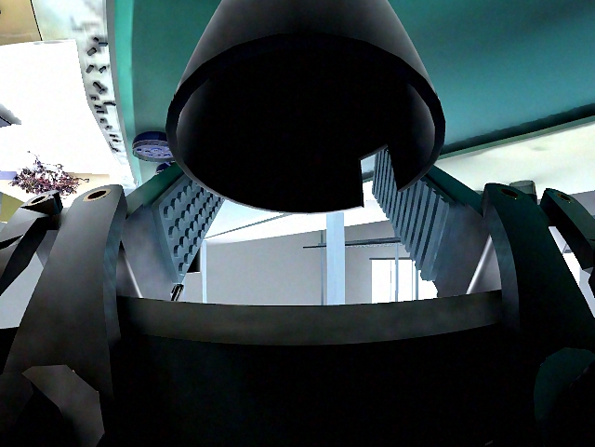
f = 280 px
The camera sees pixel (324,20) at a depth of 0.034 m.
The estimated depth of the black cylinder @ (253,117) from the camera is 0.094 m.
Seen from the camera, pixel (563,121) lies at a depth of 0.206 m.
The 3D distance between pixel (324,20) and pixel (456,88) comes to 0.234 m.
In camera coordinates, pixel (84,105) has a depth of 0.178 m.
